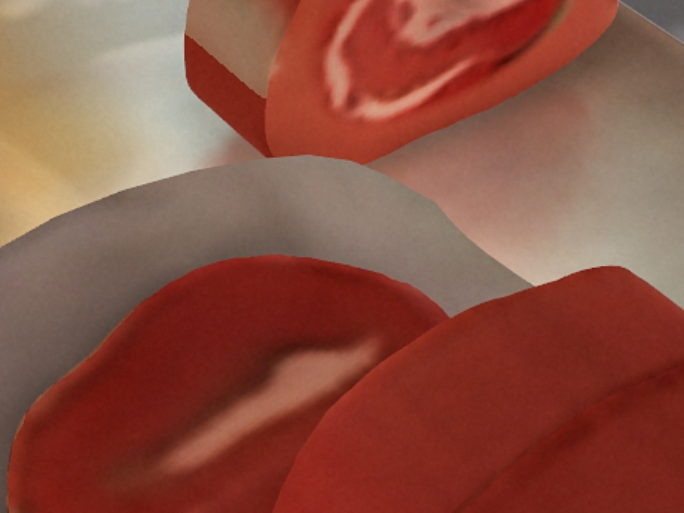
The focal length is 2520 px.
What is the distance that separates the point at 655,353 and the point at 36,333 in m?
0.122

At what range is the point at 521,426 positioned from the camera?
37.3 centimetres

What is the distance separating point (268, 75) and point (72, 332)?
0.073 metres

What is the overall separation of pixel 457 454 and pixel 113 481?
8.5cm

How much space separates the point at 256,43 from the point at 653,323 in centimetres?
13.3

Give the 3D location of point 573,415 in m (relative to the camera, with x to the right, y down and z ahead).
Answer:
(0.034, 0.024, 0.375)

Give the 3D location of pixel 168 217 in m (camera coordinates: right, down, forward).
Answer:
(-0.032, -0.007, 0.472)

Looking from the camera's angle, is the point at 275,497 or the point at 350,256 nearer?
the point at 275,497

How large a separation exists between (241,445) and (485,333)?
0.234 ft

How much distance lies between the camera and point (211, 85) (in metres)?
0.518

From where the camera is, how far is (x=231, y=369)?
17.90 inches

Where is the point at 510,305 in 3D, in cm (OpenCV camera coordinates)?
(2.6, 0.8, 39.4)

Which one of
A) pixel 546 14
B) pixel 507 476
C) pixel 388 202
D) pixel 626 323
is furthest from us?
pixel 546 14

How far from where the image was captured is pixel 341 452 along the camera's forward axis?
14.88 inches

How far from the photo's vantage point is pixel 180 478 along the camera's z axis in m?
0.436

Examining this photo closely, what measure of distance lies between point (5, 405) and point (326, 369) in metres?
0.058

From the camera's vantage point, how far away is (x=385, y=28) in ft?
1.687

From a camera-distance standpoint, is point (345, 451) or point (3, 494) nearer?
point (345, 451)

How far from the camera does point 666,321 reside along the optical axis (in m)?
0.400

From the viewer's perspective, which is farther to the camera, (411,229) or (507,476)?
(411,229)

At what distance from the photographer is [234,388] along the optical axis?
452mm

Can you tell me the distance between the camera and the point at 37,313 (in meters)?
0.456

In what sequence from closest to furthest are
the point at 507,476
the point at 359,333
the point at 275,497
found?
1. the point at 507,476
2. the point at 275,497
3. the point at 359,333
